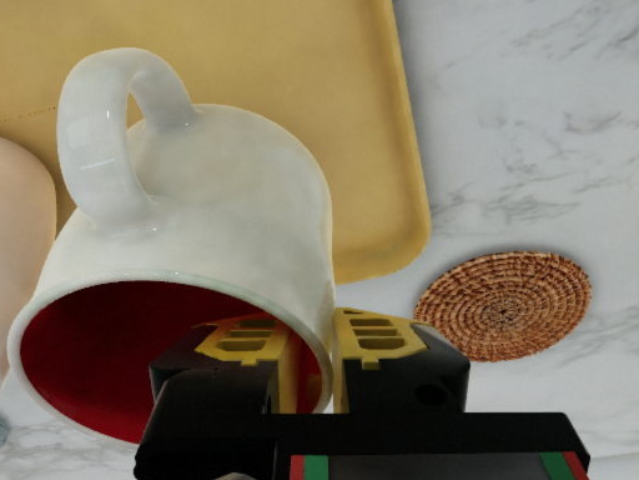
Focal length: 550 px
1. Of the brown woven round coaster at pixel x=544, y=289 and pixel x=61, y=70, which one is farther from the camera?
The more distant is the brown woven round coaster at pixel x=544, y=289.
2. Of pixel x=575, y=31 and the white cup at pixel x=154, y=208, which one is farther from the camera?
The more distant is pixel x=575, y=31.
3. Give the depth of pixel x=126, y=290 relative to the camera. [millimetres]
Somewhere near 199 millimetres.
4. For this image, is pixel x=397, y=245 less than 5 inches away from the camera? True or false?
false
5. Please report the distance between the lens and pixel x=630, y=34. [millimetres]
222 millimetres, roughly.
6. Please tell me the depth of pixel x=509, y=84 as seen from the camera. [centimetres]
Looks like 23.8 centimetres.
